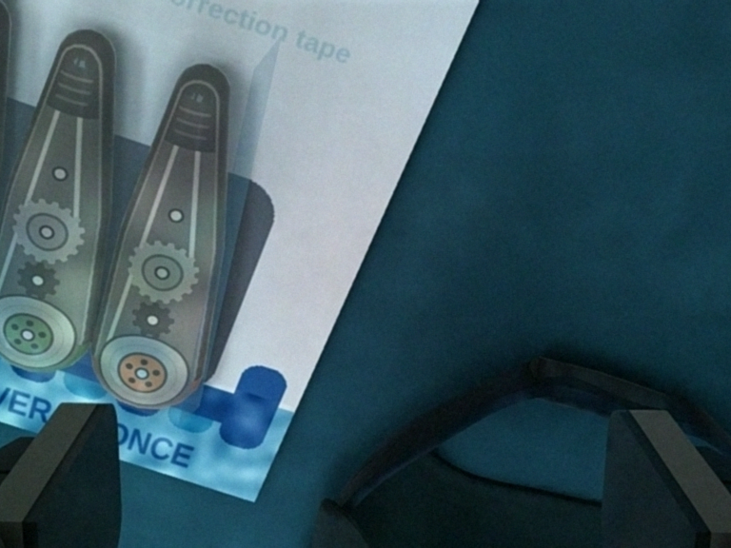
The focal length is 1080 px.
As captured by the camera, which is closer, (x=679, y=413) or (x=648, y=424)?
(x=648, y=424)

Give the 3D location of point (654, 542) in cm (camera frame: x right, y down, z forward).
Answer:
(3.4, 3.1, 12.7)

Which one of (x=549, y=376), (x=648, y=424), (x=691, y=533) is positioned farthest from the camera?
(x=549, y=376)

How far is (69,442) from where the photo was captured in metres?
0.13

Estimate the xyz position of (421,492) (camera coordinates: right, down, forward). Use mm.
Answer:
(14, 55, 270)

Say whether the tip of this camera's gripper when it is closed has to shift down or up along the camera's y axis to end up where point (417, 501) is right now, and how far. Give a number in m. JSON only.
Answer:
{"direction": "down", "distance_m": 0.030}

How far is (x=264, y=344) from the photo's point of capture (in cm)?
25.4

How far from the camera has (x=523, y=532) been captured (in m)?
0.28

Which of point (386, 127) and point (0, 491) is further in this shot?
point (386, 127)

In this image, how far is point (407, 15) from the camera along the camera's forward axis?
21.4 centimetres

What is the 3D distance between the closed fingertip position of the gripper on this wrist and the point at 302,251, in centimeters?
9.7

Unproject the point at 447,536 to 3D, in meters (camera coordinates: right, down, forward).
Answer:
(0.021, 0.067, 0.275)

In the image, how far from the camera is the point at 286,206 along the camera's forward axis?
236mm

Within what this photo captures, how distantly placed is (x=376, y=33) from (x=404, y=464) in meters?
0.10

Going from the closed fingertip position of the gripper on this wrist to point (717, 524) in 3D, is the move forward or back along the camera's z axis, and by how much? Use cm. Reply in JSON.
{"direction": "back", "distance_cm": 3.7}

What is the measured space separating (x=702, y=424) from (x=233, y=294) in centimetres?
11.0

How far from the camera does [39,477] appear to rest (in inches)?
4.80

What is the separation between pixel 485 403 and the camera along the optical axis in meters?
0.24

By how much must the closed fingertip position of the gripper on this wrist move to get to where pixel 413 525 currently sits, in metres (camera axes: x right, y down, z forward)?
(0.013, 0.036, 0.122)

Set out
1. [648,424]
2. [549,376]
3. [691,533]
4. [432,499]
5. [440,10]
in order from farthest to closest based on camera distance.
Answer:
[432,499], [549,376], [440,10], [648,424], [691,533]

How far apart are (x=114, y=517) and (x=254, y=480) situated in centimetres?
12.9

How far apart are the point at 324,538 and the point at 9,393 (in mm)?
86

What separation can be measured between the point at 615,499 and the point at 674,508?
0.03 meters

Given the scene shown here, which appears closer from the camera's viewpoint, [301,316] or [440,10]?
[440,10]

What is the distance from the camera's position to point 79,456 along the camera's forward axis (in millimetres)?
128

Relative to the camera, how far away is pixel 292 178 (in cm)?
23.2

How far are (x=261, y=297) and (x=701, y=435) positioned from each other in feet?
0.34
